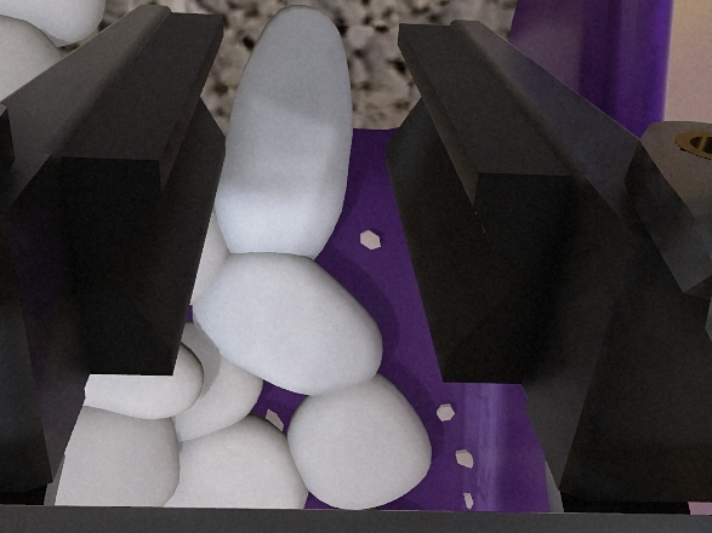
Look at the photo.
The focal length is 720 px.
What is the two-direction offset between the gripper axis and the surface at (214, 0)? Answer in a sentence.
The gripper should go 0.015m to the left and 0.010m up.
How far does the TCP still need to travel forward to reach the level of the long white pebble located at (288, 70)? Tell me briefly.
Approx. 0.006m.
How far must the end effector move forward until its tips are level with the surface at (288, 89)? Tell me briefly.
The surface at (288, 89): 0.005m.
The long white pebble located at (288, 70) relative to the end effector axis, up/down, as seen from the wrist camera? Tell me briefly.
0.002m up relative to the gripper axis.
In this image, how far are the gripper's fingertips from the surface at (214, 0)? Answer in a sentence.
It measures 0.026m.
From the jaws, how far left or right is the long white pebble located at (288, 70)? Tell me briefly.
Best guess: 0.003m to the left.
